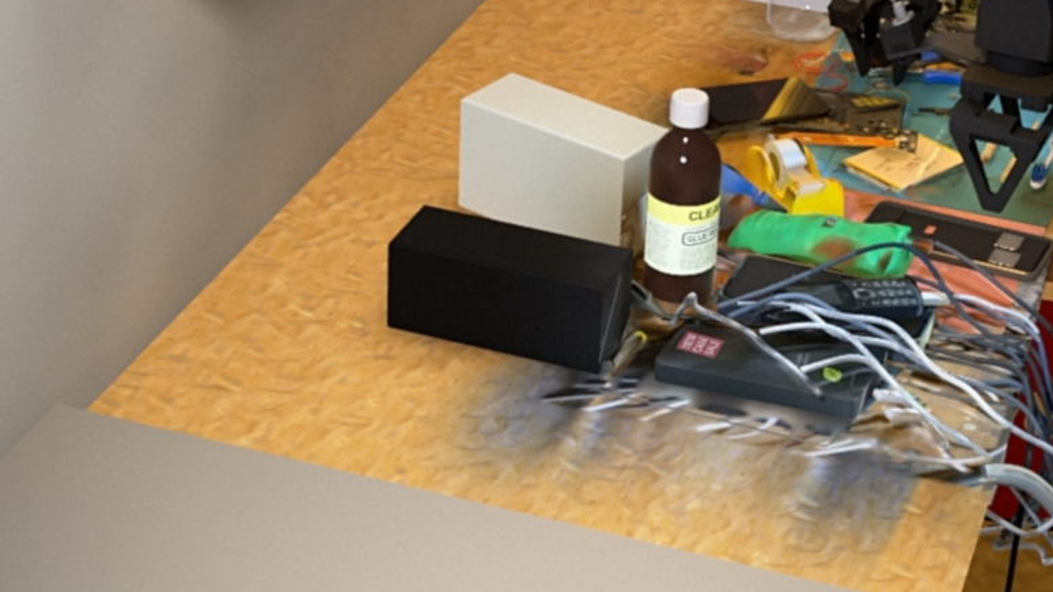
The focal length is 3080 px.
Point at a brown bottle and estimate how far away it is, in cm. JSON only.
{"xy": [680, 181], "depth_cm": 232.6}
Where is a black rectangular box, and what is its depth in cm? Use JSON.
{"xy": [440, 273], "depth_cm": 228.6}
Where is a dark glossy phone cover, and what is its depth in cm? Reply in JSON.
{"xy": [786, 102], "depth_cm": 268.2}
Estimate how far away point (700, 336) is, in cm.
230.9
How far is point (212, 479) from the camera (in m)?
2.083
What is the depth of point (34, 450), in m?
2.102
